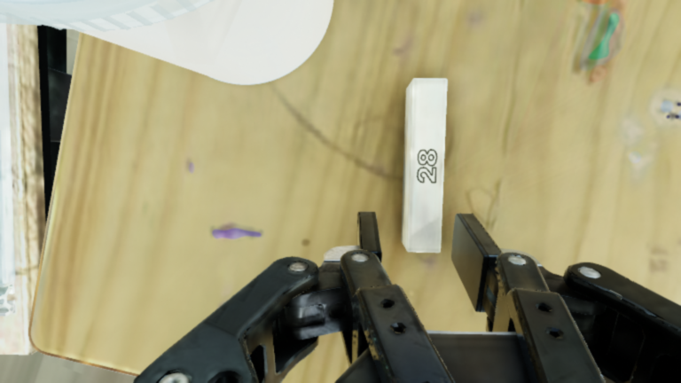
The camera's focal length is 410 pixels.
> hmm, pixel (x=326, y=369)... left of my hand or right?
left
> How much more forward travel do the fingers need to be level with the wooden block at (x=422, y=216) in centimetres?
1
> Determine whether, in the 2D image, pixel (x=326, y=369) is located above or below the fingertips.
below
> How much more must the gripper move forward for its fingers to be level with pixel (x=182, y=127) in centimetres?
5
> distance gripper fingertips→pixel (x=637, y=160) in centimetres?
12
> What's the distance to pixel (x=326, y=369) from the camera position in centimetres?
21
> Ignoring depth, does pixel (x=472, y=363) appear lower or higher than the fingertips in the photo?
lower
